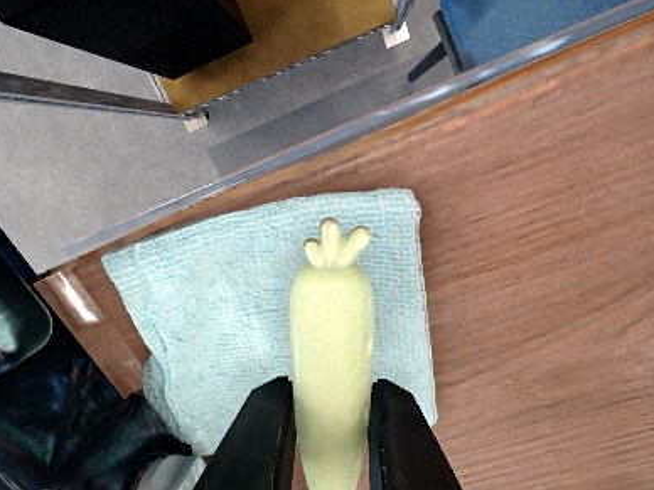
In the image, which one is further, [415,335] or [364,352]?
[415,335]

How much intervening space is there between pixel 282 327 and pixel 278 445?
1.88 inches

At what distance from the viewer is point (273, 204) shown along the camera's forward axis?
0.108 metres

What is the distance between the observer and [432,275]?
0.389 ft

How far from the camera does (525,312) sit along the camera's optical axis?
121mm

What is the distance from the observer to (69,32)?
0.345 meters

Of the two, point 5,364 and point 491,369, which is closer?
point 5,364

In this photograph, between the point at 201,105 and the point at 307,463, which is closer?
the point at 307,463

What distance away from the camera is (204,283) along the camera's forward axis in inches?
4.47

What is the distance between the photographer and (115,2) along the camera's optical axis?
327mm

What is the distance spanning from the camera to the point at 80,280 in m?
0.127

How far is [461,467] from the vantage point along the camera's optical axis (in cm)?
14.9

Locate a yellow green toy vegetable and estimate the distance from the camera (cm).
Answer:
(348, 327), 7.5 cm

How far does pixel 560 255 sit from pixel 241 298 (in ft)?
0.383

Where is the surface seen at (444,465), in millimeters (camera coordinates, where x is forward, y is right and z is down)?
(66, 25, 47)

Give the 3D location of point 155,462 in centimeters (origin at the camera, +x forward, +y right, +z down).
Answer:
(12.9, -6.7, 8.6)

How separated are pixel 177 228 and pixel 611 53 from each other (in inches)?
5.78

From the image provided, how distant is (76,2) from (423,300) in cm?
40.2
